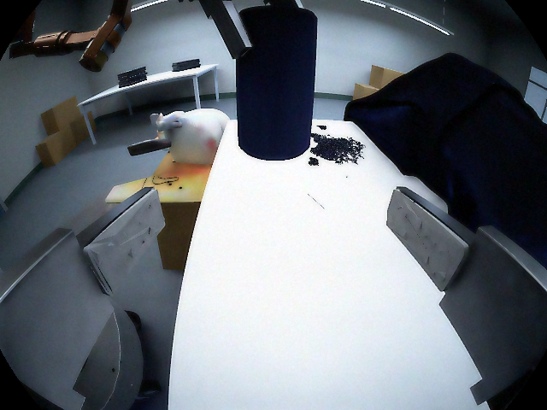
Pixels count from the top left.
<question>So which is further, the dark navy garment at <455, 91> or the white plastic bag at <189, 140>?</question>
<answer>The white plastic bag lies farther out.</answer>
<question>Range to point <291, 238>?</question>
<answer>That's 11.3in.</answer>
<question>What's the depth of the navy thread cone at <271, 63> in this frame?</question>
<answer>Looks like 4.3in.</answer>
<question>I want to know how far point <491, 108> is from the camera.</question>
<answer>About 8.4in.</answer>
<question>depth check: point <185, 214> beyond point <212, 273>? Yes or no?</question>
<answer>Yes</answer>
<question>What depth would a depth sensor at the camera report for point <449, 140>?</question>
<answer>It's 11.0in away.</answer>
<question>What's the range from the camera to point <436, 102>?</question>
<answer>11.3in.</answer>
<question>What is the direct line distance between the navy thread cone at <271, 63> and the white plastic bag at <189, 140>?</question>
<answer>Best guess: 22.7in.</answer>
